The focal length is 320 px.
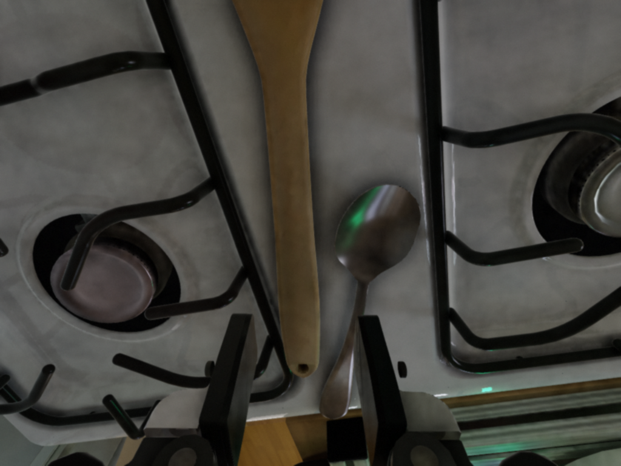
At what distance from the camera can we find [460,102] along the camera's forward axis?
6.56 inches

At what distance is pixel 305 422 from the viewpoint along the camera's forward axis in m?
0.330

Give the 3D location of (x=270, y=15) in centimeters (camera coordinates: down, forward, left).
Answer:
(-8.2, 11.9, 1.5)

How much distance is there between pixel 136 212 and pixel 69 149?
0.083m

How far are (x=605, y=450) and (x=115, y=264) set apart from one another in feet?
1.413

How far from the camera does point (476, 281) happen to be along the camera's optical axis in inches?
8.58

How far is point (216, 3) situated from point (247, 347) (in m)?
0.134

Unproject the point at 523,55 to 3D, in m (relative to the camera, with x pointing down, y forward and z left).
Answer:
(-0.088, 0.157, -0.106)

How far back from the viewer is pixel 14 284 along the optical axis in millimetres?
228

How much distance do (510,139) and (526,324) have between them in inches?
6.58

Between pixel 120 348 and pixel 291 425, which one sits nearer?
pixel 120 348

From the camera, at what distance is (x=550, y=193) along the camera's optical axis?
19.9cm

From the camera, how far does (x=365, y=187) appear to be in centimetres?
16.3

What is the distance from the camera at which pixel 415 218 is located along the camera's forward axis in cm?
15.6

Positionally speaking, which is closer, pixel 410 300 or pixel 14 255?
pixel 410 300

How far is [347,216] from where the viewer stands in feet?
0.513

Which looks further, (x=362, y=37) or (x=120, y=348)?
(x=120, y=348)
